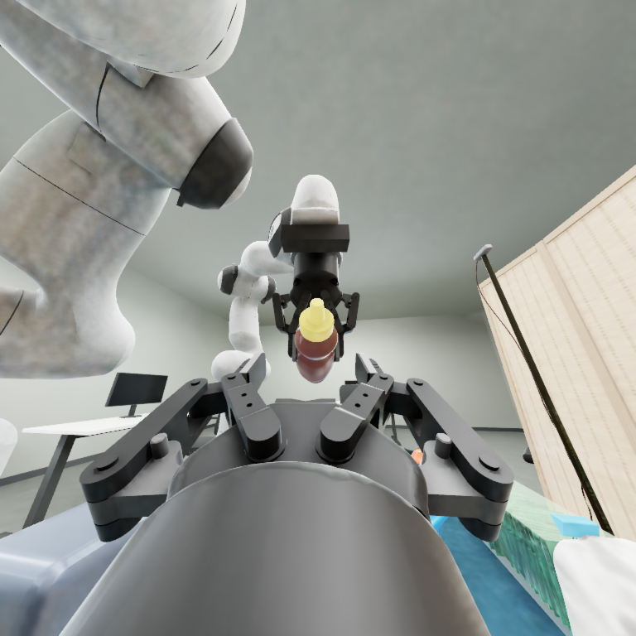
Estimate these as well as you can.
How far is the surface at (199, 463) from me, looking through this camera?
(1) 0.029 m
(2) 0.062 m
(2)
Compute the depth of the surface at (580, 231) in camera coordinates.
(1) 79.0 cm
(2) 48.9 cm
(1)
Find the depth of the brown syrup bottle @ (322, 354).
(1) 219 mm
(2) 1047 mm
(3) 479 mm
(1)
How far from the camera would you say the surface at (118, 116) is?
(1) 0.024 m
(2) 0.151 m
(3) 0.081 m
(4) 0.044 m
(2)
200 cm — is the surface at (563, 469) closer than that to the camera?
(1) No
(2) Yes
(2)
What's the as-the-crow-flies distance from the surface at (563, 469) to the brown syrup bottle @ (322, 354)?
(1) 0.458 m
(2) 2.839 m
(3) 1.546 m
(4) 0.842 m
(3)
